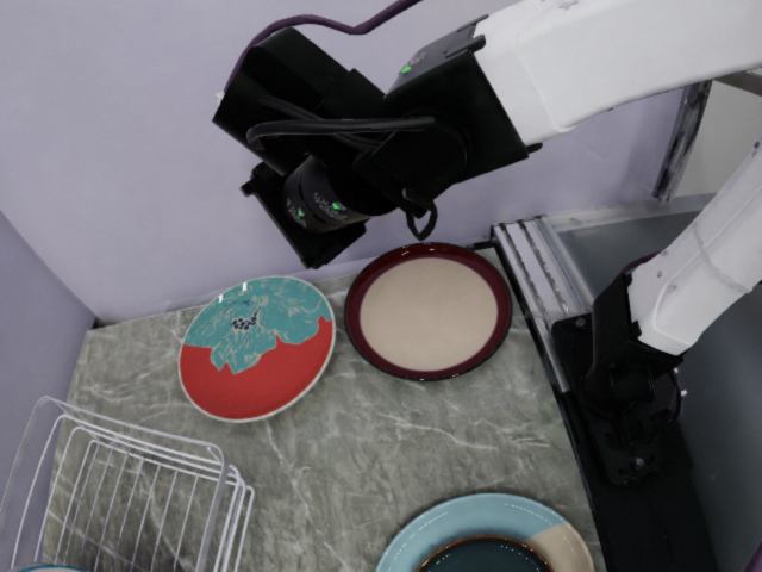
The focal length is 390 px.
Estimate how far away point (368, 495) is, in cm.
35.4
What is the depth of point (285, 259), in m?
0.591
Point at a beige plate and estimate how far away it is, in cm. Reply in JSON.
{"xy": [419, 308], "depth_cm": 48.3}
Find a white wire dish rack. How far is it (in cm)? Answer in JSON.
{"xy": [5, 501], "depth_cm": 25.3}
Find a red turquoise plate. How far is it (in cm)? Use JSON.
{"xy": [251, 367], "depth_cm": 45.9}
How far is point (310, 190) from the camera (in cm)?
23.4
